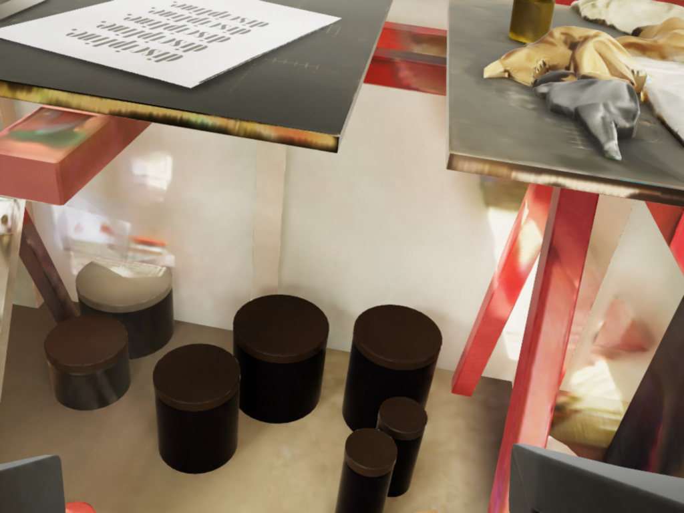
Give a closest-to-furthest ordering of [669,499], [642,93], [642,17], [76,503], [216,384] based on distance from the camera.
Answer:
[669,499], [642,93], [642,17], [76,503], [216,384]

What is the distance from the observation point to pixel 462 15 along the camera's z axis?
32.52 inches

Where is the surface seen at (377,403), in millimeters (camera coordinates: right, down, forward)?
(72, 294, 1308)

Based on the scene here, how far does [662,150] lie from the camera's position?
51.1 centimetres

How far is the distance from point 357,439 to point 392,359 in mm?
180

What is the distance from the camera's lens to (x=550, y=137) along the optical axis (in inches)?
20.05

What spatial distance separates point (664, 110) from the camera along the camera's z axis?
56.6 centimetres

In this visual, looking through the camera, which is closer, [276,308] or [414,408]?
[414,408]

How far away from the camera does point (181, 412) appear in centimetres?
116.8

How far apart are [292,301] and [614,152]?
1.007m

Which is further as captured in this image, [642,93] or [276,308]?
[276,308]

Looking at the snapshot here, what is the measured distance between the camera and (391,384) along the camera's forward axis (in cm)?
127.4

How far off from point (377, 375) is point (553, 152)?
0.851m

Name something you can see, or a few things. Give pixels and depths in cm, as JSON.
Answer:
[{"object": "dark rag", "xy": [604, 100], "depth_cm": 52.8}, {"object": "tan rag", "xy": [556, 53], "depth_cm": 63.5}, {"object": "white paper sheet", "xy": [163, 27], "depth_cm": 63.4}]

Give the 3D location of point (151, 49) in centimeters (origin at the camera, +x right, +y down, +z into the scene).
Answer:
(-16.6, -18.1, 57.2)

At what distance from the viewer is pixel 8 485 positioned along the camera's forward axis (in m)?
0.109

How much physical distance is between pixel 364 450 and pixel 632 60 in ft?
2.452

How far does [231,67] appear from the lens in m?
0.554
